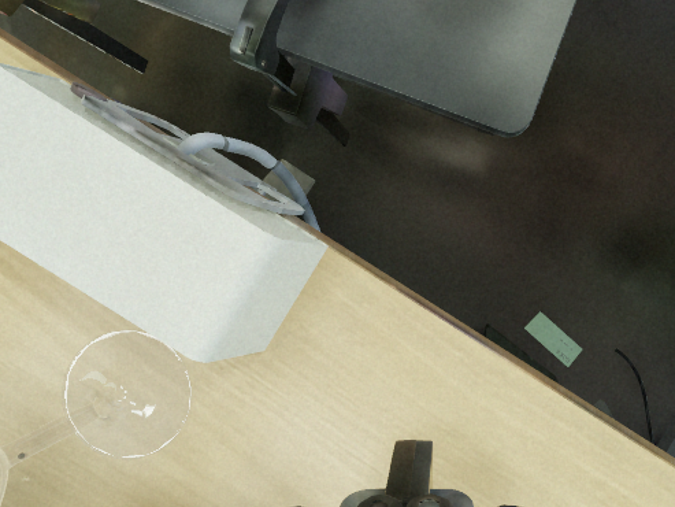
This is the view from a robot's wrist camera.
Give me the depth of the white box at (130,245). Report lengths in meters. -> about 0.260 meters
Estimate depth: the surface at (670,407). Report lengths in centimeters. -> about 89.6 centimeters
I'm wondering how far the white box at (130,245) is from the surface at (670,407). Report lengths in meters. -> about 1.104 meters
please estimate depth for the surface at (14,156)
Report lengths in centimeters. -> about 27.1 centimeters
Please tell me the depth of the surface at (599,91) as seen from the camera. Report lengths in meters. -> about 0.899 meters
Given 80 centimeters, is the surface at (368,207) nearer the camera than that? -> no
